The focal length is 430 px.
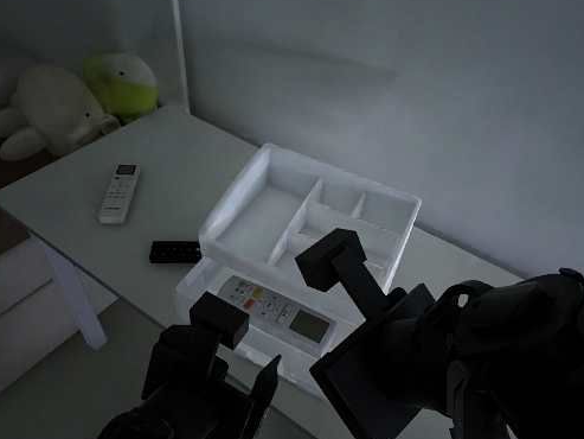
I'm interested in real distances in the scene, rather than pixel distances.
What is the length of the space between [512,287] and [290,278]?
0.288m

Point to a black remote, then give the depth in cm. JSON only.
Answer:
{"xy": [166, 248], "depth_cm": 76.7}

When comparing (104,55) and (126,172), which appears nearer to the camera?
(126,172)

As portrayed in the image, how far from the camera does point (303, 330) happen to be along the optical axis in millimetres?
501

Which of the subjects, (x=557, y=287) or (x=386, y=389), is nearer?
(x=557, y=287)

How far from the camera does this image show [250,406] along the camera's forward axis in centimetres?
35.9

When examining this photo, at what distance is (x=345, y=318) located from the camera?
1.516 ft

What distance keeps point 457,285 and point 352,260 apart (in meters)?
0.080

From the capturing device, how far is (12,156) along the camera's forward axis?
1041mm

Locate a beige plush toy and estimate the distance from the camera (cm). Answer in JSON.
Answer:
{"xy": [47, 119], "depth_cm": 101.3}

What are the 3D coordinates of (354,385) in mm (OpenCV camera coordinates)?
(42, 110, 285)

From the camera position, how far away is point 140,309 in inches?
27.52

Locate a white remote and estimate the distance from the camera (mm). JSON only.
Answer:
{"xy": [122, 191], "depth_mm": 861}

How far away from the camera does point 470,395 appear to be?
202mm

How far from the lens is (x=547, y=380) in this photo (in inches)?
6.47

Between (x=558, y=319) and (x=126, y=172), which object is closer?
(x=558, y=319)

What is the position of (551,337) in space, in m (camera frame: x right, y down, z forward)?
(0.103, 0.047, 0.166)

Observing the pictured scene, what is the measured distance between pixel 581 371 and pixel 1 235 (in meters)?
1.054

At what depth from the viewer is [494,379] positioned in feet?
0.562

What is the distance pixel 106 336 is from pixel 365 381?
1137 mm
